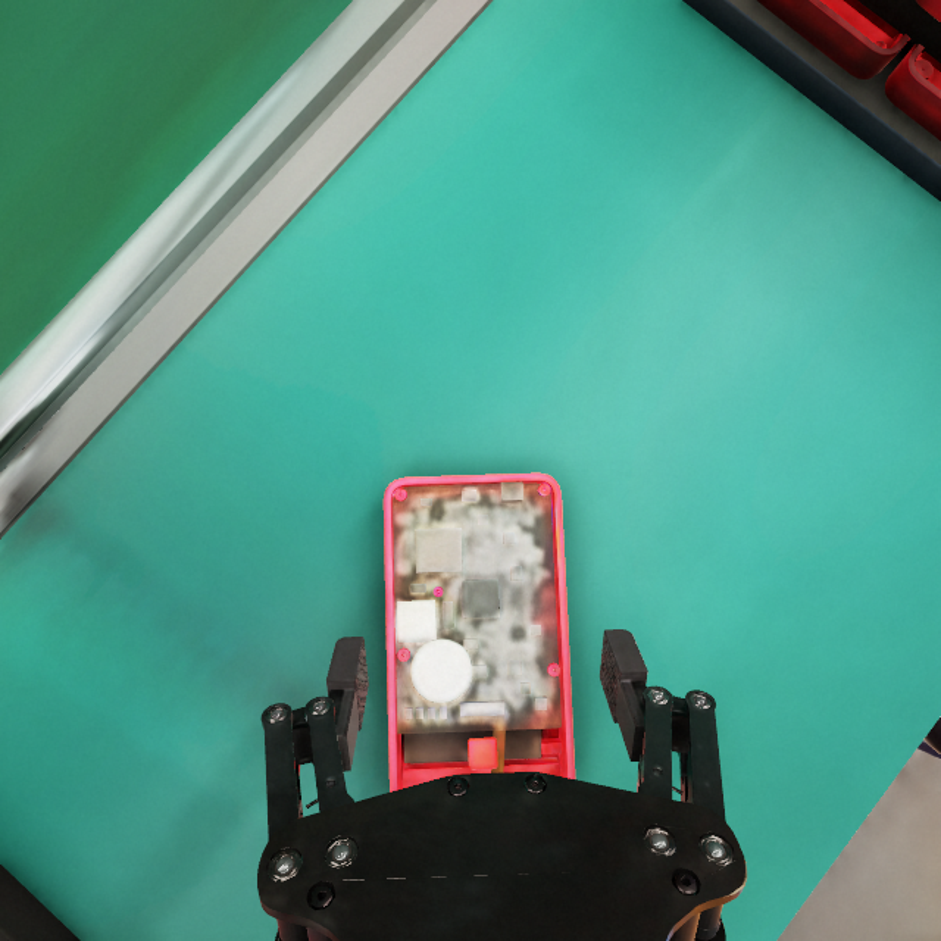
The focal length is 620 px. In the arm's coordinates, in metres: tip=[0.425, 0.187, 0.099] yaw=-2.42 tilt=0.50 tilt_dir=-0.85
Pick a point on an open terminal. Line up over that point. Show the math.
Open terminal: at (446, 546)
Going straight down, the gripper lands at: (480, 640)
Gap right in the image ≈ -0.011 m
Gap up in the image ≈ 0.033 m
Image right, in the arm's axes = (cos(yaw), sin(yaw)) = (cos(-2.42), sin(-2.42)) = (-0.751, -0.661)
Image up, in the arm's axes = (-sin(yaw), cos(yaw)) = (0.661, -0.751)
Move = gap right × image right + gap up × image up = -0.011 × (-0.751, -0.661) + 0.033 × (0.661, -0.751) = (0.030, -0.018) m
New position = tip + move = (0.425, 0.187) + (0.030, -0.018) = (0.455, 0.169) m
Length of the move = √(0.030² + (-0.018)²) = 0.035 m
Already lined up (within 0.02 m)? 0.035 ≥ 0.02, so no
